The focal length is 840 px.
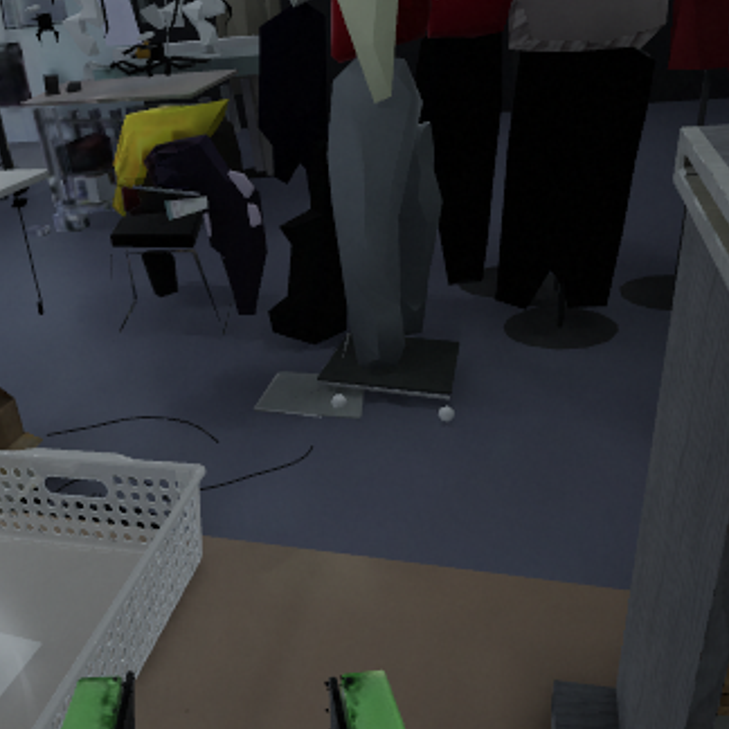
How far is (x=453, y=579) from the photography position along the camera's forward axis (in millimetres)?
565

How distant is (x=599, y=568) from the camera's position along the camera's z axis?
195.8cm

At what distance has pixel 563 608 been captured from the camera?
53.8 centimetres

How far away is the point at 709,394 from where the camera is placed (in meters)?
0.283

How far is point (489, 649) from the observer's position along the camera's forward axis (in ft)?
1.660

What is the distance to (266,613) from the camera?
53.5 cm

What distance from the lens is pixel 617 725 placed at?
42.8 cm
